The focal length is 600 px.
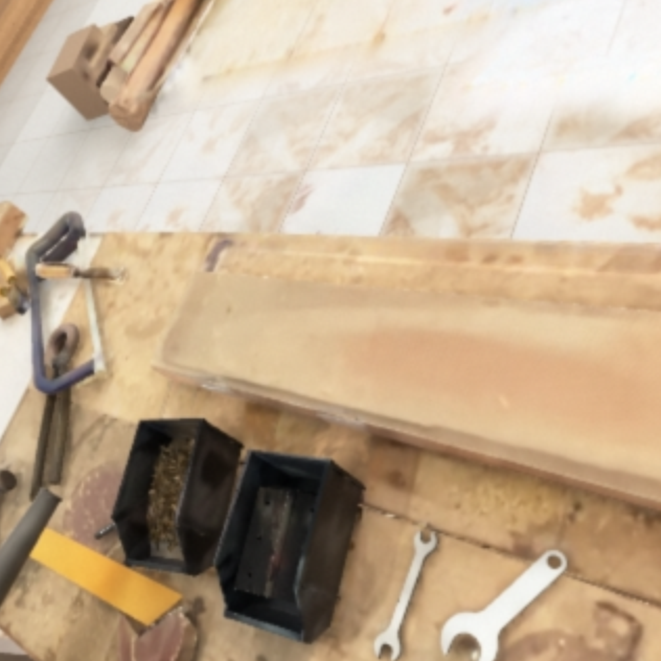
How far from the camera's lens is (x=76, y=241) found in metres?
0.995

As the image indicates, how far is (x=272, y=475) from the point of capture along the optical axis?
0.566 metres

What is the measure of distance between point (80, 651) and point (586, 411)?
0.557m

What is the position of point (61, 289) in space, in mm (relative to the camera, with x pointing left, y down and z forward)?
(443, -66, 974)

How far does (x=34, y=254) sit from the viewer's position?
3.394 ft

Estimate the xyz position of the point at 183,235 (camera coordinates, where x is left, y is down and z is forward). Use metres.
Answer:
(0.216, -0.136, 0.883)

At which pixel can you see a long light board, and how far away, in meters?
[538, 400], 0.474 meters

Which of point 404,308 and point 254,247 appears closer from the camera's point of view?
point 404,308

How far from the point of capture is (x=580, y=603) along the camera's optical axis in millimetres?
429

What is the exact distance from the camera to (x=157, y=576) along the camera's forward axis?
0.604 m

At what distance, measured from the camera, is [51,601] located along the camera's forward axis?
65.4 cm

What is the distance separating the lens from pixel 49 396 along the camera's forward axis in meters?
0.825

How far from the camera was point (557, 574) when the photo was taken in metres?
0.442

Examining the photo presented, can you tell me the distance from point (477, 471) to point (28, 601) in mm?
551

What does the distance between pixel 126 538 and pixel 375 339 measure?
32.1 cm

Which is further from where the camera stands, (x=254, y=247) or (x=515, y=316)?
(x=254, y=247)

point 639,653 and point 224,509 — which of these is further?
point 224,509

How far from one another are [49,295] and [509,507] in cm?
81.4
